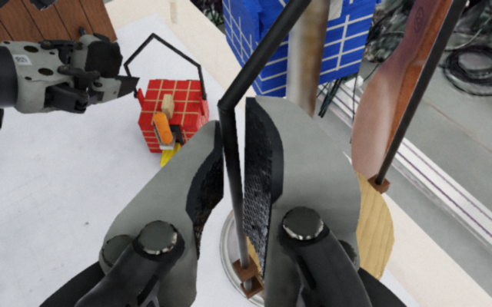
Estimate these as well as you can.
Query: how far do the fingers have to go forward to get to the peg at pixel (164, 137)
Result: I'd say 22.4 cm.
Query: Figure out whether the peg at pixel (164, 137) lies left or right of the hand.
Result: Pretty sure it's left.
